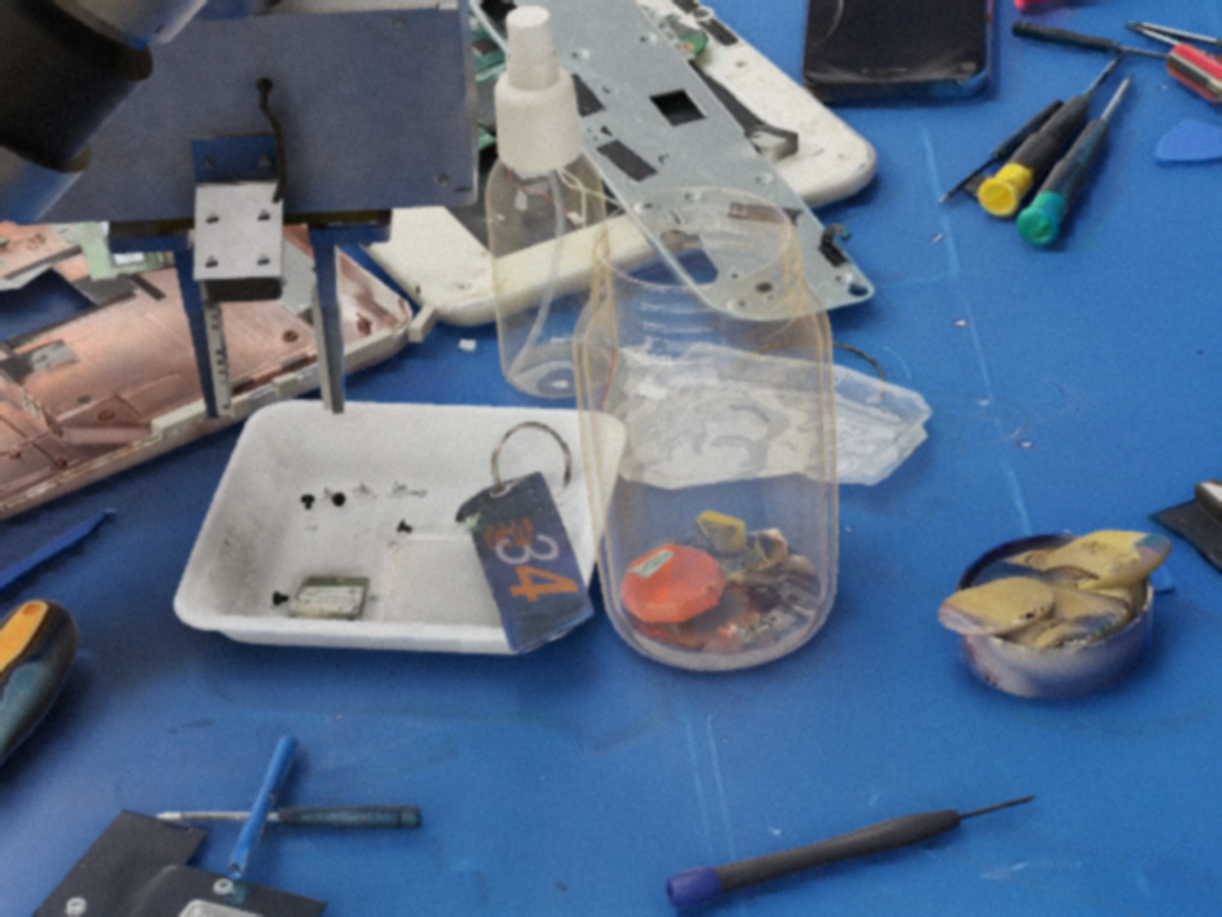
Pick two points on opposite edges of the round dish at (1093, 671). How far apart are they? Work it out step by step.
Real size ≈ 5.6 cm
Opposite edges: (977, 677), (1151, 625)
Size in pixels = √((1151 - 977)² + (677 - 625)²) = 182 px
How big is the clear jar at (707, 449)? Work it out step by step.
Real size ≈ 15.0 cm
Opposite edges: (692, 187), (721, 670)
Size in pixels = √((721 - 692)² + (670 - 187)²) = 484 px
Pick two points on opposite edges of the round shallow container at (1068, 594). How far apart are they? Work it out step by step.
Real size ≈ 6.8 cm
Opposite edges: (949, 628), (1155, 570)
Size in pixels = √((1155 - 949)² + (628 - 570)²) = 214 px
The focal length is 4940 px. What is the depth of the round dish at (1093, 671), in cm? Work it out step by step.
Distance from the camera = focal length · real size / size in pixels = 4940 · 5.6 / 182 = 152.0 cm
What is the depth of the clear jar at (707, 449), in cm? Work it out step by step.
Distance from the camera = focal length · real size / size in pixels = 4940 · 15.0 / 484 = 153.1 cm
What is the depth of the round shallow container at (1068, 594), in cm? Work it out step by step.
Distance from the camera = focal length · real size / size in pixels = 4940 · 6.8 / 214 = 157.0 cm
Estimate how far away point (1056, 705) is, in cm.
152.2
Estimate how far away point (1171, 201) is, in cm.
176.6
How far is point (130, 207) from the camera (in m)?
1.547
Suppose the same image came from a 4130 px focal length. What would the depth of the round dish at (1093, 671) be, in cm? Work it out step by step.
Distance from the camera = focal length · real size / size in pixels = 4130 · 5.6 / 182 = 127.1 cm
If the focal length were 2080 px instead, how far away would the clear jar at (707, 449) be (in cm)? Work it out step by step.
Distance from the camera = focal length · real size / size in pixels = 2080 · 15.0 / 484 = 64.5 cm
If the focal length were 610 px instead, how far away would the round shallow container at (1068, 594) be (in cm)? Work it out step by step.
Distance from the camera = focal length · real size / size in pixels = 610 · 6.8 / 214 = 19.4 cm
